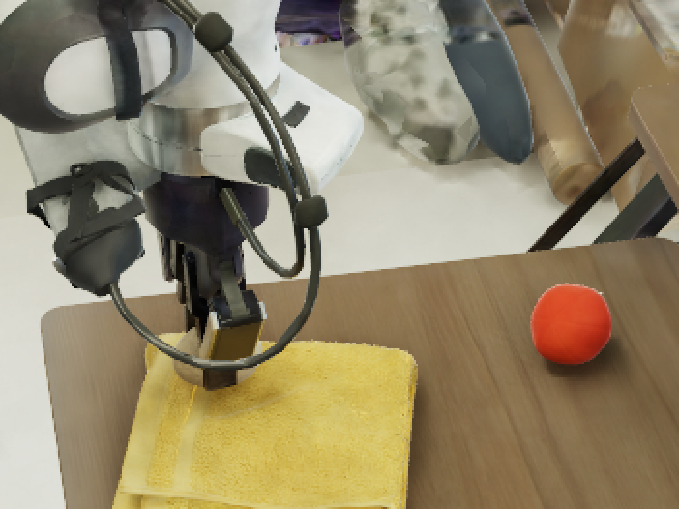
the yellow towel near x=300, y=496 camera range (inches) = 45.4
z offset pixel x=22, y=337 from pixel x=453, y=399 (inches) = 42.3
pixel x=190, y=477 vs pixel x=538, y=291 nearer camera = pixel x=190, y=477
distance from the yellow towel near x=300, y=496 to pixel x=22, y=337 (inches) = 47.8
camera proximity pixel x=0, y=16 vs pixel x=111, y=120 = pixel x=0, y=16
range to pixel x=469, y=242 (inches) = 97.4
